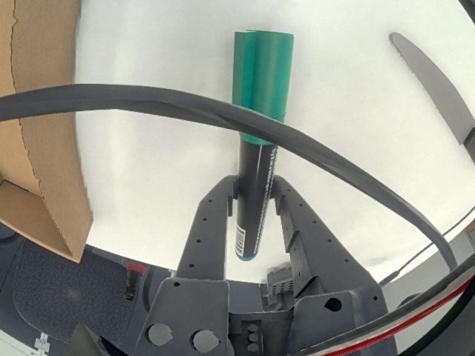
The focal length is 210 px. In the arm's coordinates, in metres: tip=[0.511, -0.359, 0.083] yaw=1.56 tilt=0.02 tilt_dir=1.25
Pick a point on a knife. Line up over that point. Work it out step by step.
Knife: at (453, 105)
Where the gripper would land: (241, 158)
Gap right in the image ≈ 0.144 m
Gap up in the image ≈ 0.060 m
Image right, in the arm's axes = (cos(yaw), sin(yaw)) = (cos(1.56), sin(1.56)) = (0.011, 1.000)
Image up, in the arm's axes = (-sin(yaw), cos(yaw)) = (-1.000, 0.011)
Move = gap right × image right + gap up × image up = 0.144 × (0.011, 1.000) + 0.060 × (-1.000, 0.011) = (-0.058, 0.145) m
Target = tip + move = (0.511, -0.359) + (-0.058, 0.145) = (0.453, -0.214) m
Length of the move = √((-0.058)² + 0.145²) = 0.156 m
Already lined up (within 0.02 m)? 0.156 ≥ 0.02, so no
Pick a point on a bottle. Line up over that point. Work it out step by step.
Bottle: at (130, 290)
Where the gripper would land: (241, 158)
Gap right in the image ≈ -0.201 m
Gap up in the image ≈ -0.343 m
Image right, in the arm's axes = (cos(yaw), sin(yaw)) = (cos(1.56), sin(1.56)) = (0.011, 1.000)
Image up, in the arm's axes = (-sin(yaw), cos(yaw)) = (-1.000, 0.011)
Move = gap right × image right + gap up × image up = -0.201 × (0.011, 1.000) + (-0.343) × (-1.000, 0.011) = (0.341, -0.205) m
Target = tip + move = (0.511, -0.359) + (0.341, -0.205) = (0.852, -0.564) m
Length of the move = √(0.341² + (-0.205)²) = 0.398 m
Already lined up (within 0.02 m)? 0.398 ≥ 0.02, so no
